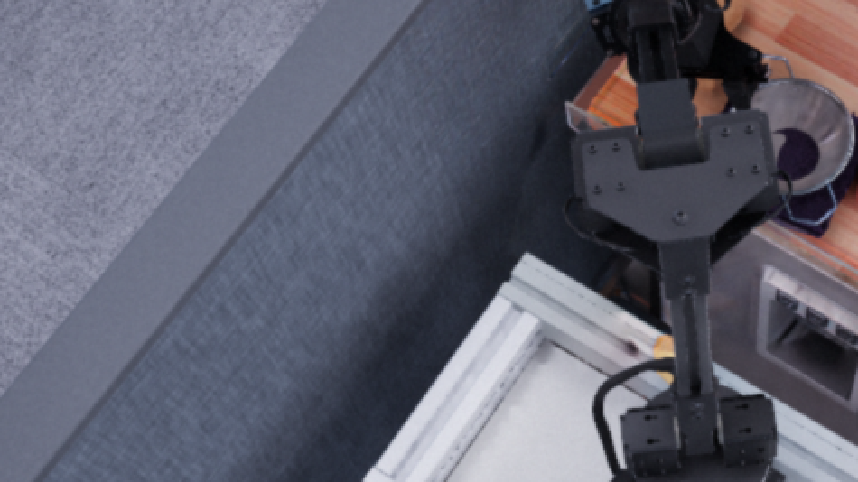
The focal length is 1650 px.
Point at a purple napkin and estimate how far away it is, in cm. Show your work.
Location: (792, 161)
Endpoints: (776, 155), (820, 151)
Span in pixels = √((820 - 776)² + (155 - 151)²) = 44 px
Actual span ≈ 3.2 cm
Distance = focal length · actual span / span in pixels = 1650 · 3.2 / 44 = 120.0 cm
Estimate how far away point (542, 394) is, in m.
1.26
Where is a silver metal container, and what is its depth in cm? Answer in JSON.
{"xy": [835, 152], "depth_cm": 122.5}
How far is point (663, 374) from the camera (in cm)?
120.7
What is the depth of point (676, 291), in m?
0.86
